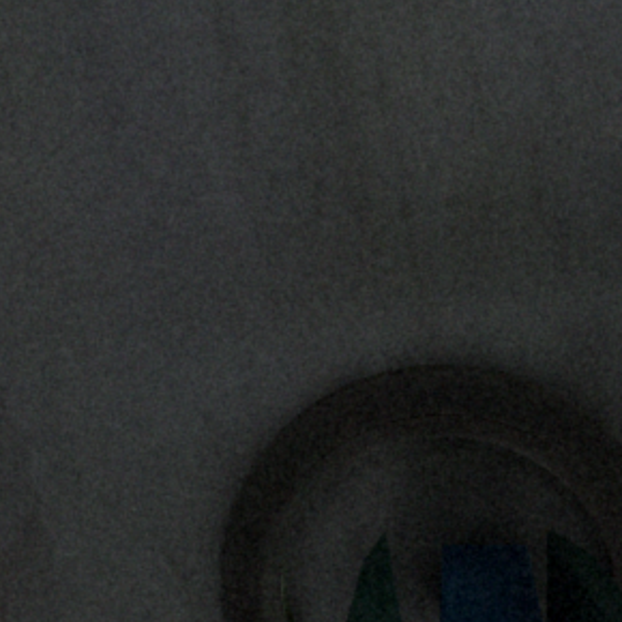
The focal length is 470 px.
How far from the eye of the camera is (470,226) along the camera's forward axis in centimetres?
9.2

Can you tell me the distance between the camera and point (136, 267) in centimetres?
11.7

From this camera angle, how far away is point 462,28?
0.267 ft

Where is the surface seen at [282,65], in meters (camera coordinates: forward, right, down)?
(0.095, -0.004, -0.052)

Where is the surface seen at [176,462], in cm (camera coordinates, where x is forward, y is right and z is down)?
(12.7, -2.5, 3.1)

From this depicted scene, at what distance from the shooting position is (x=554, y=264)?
3.49 inches

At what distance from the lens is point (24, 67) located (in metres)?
0.111

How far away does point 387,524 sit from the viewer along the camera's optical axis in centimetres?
11.7

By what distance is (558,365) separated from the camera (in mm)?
94

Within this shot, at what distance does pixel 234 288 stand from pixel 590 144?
0.082 metres

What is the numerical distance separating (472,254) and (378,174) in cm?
2.6

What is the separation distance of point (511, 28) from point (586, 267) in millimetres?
51

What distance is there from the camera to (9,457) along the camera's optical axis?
0.457 ft
